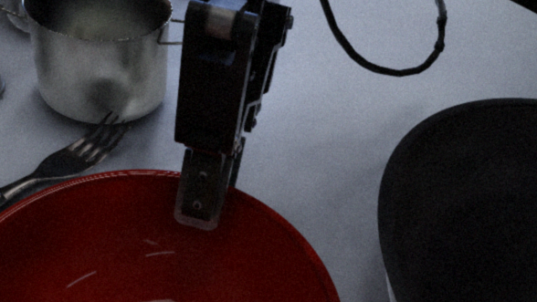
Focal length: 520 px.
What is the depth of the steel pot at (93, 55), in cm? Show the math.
True span ≈ 10.1 cm
Opposite edges: (36, 72), (171, 5)
Span in pixels = √((171 - 36)² + (72 - 5)²) = 151 px
Distance = focal length · true span / span in pixels = 520 · 10.1 / 151 = 34.8 cm
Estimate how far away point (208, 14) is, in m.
0.18
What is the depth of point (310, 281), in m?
0.23
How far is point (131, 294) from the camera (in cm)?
26.3
